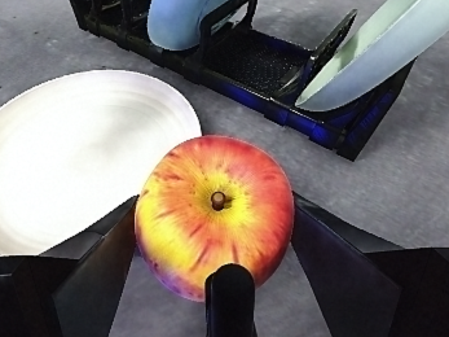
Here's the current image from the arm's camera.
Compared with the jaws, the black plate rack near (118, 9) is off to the left.
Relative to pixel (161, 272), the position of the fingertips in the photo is higher.
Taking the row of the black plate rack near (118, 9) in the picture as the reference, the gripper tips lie below it.
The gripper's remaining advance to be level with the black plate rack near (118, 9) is 35 cm.
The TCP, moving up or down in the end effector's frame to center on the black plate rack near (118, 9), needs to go 12 cm up.
